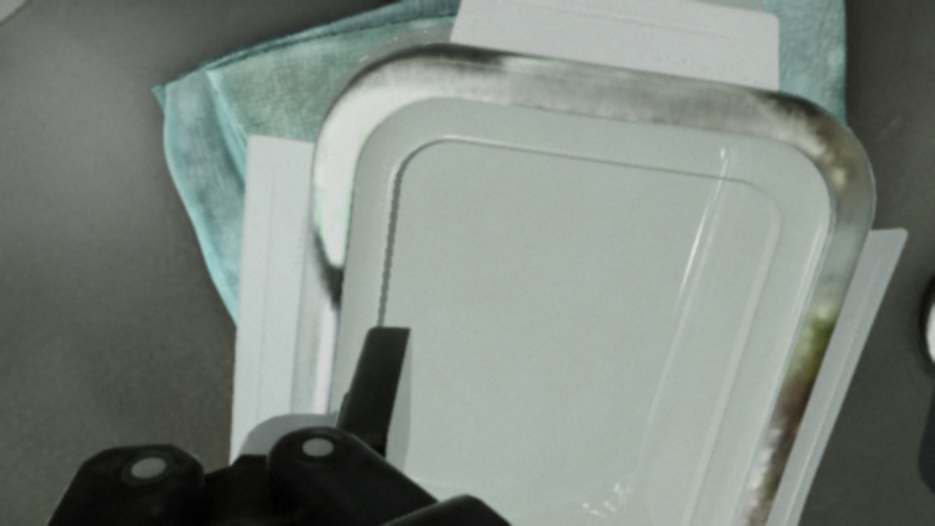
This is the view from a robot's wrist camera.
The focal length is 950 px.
Q: The surface at (910, 146): lateral and vertical shift needed to align the TCP in meters?
A: Right by 0.103 metres, up by 0.004 metres
Q: The surface at (132, 402): lateral and vertical shift needed to align the TCP in meters?
A: Left by 0.162 metres, down by 0.092 metres
Q: The surface at (143, 86): lateral and vertical shift needed to align the TCP in meters?
A: Left by 0.141 metres, up by 0.024 metres
Q: The surface at (910, 146): still ahead of the fingertips after they advance 0.073 metres in the direction they face? Reply YES or NO.
A: YES
